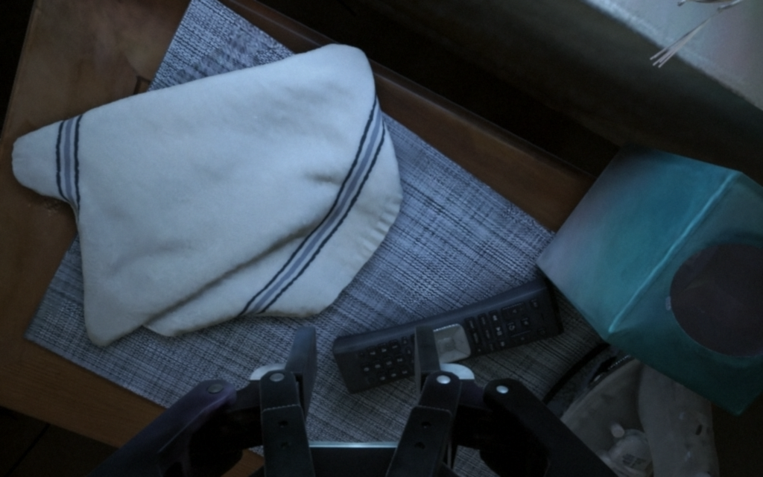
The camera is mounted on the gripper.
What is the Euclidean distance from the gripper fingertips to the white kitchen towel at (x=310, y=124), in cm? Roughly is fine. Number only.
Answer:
21
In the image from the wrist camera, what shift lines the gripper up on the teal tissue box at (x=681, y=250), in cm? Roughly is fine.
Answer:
right: 17, then up: 2
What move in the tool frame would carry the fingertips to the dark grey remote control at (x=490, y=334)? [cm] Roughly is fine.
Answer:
right: 10, then down: 9, then forward: 18
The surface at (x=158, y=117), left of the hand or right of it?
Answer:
left
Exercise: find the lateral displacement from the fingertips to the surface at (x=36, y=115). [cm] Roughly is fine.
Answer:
left: 25
